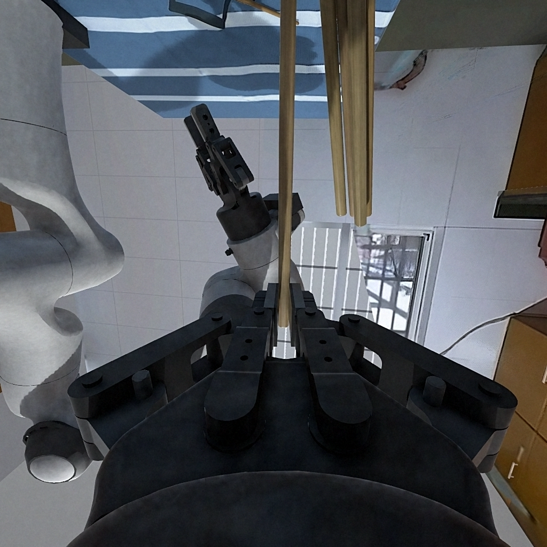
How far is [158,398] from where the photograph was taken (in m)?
0.079

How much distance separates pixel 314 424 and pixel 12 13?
0.506m

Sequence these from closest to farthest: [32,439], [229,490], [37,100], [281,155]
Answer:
[229,490] < [281,155] < [37,100] < [32,439]

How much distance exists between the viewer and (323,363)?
75 mm

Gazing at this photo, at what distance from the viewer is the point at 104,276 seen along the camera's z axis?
455 millimetres

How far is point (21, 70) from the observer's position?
1.008 ft

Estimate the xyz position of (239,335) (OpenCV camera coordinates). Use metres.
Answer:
(-0.012, 0.022, 0.089)

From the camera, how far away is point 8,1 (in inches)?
11.20

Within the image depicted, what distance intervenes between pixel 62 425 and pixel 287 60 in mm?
607

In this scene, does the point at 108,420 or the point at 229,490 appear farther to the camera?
the point at 108,420

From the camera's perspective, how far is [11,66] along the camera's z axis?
300 millimetres

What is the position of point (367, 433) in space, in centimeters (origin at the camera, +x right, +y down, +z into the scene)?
(2.1, 3.6, 5.7)

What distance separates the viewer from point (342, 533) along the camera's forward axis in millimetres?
22

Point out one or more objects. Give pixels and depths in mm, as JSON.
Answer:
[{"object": "tan wooden chopstick", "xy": [283, 234], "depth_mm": 138}]

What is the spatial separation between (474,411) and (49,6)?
57.5 centimetres

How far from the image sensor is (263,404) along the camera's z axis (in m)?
0.068

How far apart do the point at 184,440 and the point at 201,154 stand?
0.379m

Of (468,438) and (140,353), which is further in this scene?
(140,353)
